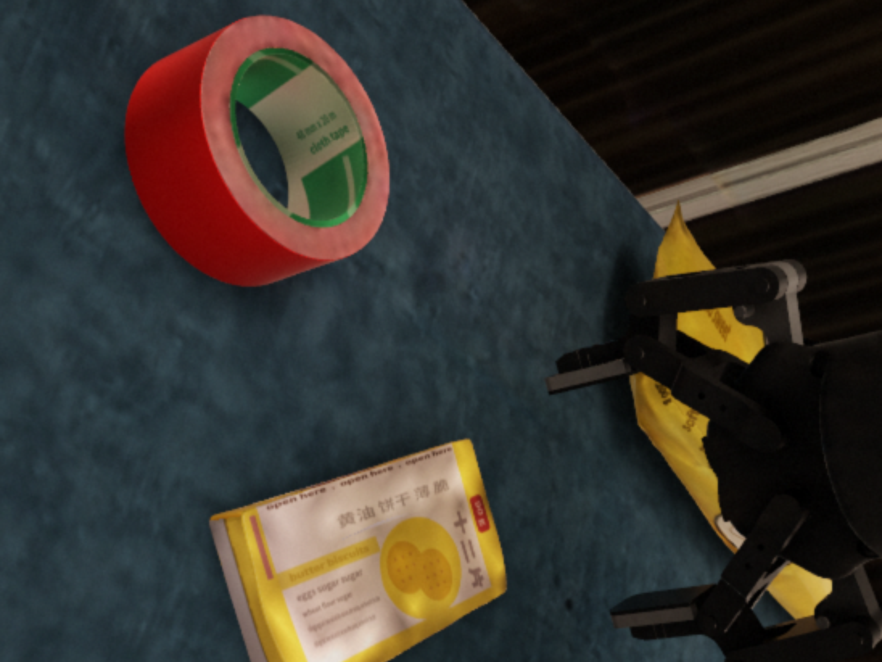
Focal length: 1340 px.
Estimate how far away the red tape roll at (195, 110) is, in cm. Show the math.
True size ≈ 9.7 cm
Edge pixels: (200, 40), (313, 268)
Size in the image = √((313 − 200)² + (268 − 40)²) = 254 px
Depth = focal length × true size ÷ size in the image = 1340 × 9.7 ÷ 254 = 51.2 cm
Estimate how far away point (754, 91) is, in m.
1.002
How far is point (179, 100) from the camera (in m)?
0.512
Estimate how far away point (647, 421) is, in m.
0.770
